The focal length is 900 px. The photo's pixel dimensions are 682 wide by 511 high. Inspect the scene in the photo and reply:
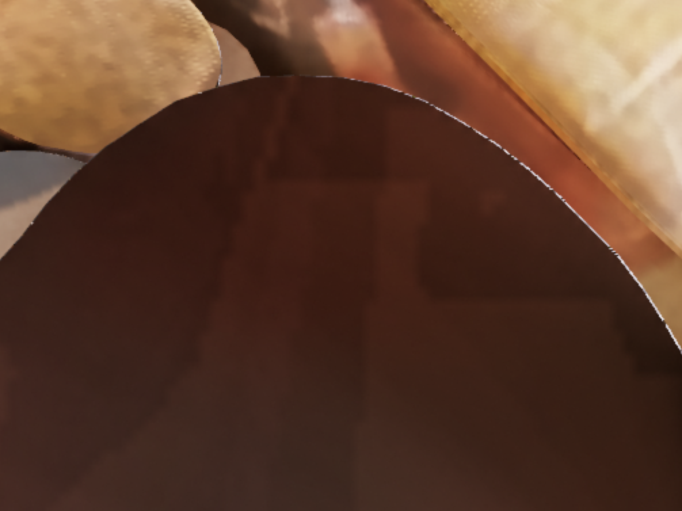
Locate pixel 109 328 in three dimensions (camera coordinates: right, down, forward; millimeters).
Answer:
(-19, 6, 73)

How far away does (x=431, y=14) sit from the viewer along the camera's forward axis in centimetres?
25.2

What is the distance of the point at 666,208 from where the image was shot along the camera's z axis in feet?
0.78

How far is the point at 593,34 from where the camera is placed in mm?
250

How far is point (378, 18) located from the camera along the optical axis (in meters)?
0.26

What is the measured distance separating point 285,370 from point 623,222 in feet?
0.65

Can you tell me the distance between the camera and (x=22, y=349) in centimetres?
7.2

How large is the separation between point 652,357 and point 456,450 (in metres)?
0.02

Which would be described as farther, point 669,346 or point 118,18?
point 118,18

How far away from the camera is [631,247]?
25.3 centimetres

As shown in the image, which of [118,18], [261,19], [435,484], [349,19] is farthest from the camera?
[261,19]

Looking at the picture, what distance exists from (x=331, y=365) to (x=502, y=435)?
14mm

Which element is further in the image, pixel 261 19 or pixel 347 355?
pixel 261 19

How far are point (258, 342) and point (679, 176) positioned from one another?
196mm

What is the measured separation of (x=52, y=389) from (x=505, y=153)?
0.04 meters

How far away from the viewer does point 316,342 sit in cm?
7.3

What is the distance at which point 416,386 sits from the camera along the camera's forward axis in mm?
72

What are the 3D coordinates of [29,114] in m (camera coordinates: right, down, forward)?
(-0.077, -0.035, 0.221)

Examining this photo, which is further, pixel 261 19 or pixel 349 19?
pixel 261 19

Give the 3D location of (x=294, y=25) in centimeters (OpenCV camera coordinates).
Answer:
(-1.5, -7.3, 28.6)

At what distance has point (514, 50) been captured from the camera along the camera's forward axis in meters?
0.24

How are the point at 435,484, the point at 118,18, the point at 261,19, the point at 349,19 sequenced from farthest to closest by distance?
the point at 261,19 > the point at 349,19 > the point at 118,18 > the point at 435,484
